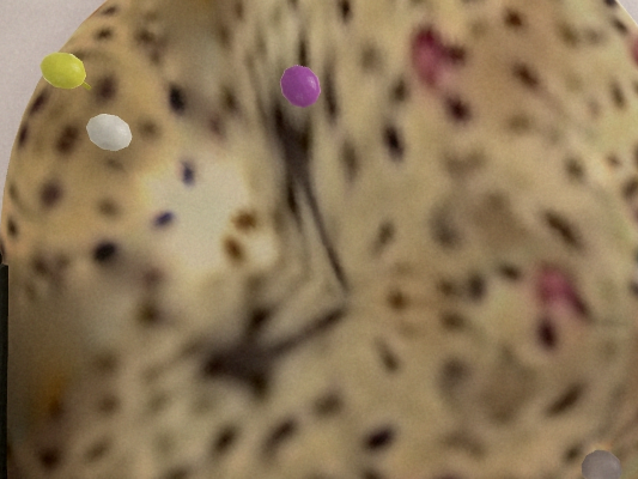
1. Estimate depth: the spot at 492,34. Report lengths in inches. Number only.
3.4
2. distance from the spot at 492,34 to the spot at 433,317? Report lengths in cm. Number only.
2.9
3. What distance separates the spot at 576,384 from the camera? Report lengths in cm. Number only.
8.5
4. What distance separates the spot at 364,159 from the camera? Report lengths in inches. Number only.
3.4
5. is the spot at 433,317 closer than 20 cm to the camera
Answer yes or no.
Yes.
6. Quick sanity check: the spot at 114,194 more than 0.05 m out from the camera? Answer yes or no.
Yes.
